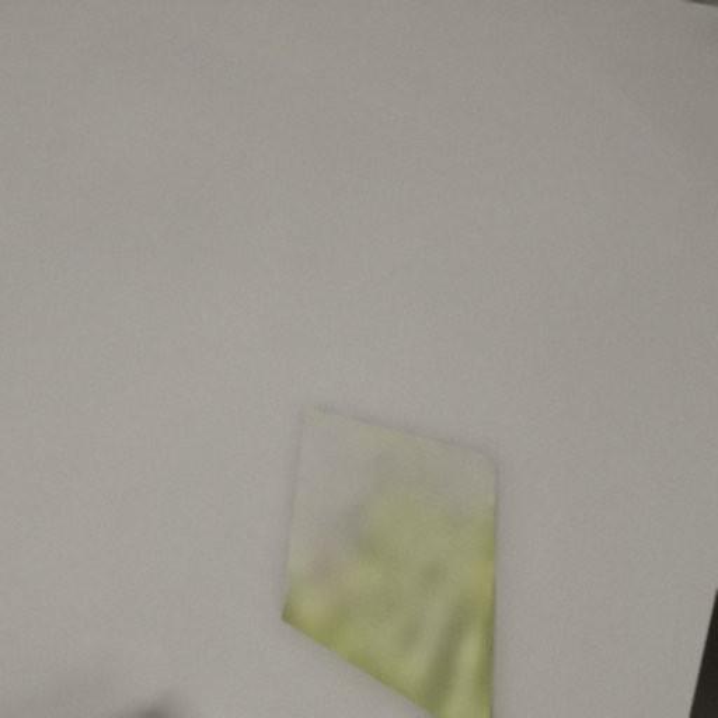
- how far away is the surface at <344, 397> from the camera in this shot
Answer in m. Use a full sentence.
- The image puts the surface at <344, 397> at a depth of 0.232 m.
- how far away is the surface at <276, 577> from the camera in this shot
Answer in m. Use a full sentence.
- The image puts the surface at <276, 577> at a depth of 0.194 m.
- how far away is the surface at <208, 37> from the camera in this shot
Answer in m. Use a full sentence.
- The image puts the surface at <208, 37> at a depth of 0.412 m.
